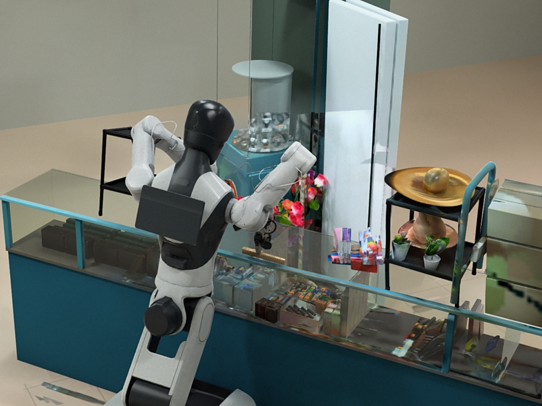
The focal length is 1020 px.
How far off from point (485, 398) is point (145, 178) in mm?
1594

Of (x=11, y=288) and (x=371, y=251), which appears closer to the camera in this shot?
(x=371, y=251)

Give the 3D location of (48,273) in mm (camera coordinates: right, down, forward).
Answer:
(-1062, 338, 4878)

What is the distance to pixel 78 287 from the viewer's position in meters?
4.819

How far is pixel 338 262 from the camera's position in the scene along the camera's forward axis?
4.222 meters

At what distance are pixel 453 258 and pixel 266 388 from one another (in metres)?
1.051

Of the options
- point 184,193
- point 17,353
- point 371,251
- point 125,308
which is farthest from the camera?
point 17,353

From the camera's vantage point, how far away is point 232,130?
400.0cm

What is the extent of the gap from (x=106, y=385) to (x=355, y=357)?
1.386m

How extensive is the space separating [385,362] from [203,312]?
0.771m

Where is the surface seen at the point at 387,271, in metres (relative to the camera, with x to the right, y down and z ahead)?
(0.460, 0.270, 4.038)

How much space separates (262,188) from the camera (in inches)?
153.37

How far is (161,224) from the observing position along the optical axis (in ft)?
12.754

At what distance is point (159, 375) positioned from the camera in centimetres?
405.0

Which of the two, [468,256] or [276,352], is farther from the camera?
[276,352]

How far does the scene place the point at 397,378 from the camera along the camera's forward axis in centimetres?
417.4

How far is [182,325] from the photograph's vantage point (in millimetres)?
4028
